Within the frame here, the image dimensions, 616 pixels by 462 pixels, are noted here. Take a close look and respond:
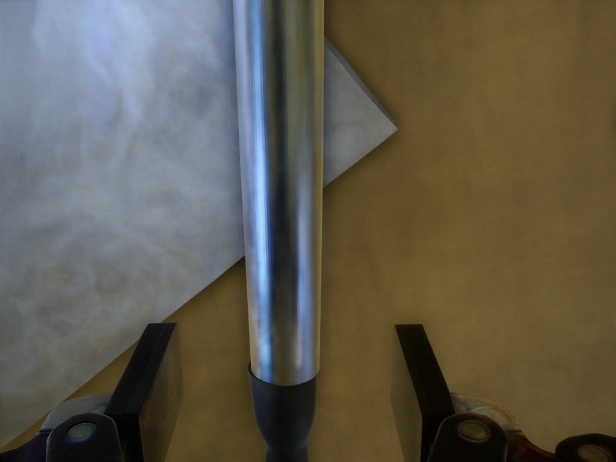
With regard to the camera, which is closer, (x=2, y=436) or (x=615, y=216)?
(x=615, y=216)

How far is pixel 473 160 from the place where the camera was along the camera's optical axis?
0.175m

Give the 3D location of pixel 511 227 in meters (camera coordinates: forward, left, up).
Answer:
(0.181, -0.058, 0.001)

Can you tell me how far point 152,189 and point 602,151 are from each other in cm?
12.4

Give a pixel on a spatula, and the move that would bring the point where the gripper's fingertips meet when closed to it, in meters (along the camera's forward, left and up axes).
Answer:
(296, 118), offset (-0.013, -0.002, 0.056)

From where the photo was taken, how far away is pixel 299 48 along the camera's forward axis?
5.55 inches

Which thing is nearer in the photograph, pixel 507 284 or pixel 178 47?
pixel 178 47

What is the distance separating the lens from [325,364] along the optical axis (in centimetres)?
19.7

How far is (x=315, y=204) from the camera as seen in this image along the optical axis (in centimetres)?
15.5

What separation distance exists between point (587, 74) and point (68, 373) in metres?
0.172

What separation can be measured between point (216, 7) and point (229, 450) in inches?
5.41

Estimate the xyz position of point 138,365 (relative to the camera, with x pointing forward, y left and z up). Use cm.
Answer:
(13.3, 3.6, -2.8)

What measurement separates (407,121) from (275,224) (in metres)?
0.048

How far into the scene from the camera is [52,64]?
0.538ft

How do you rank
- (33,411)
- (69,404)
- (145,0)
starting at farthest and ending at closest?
(33,411), (145,0), (69,404)

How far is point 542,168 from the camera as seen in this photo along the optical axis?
175 mm

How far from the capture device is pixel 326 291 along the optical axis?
18.8 centimetres

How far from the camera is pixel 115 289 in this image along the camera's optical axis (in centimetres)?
18.6
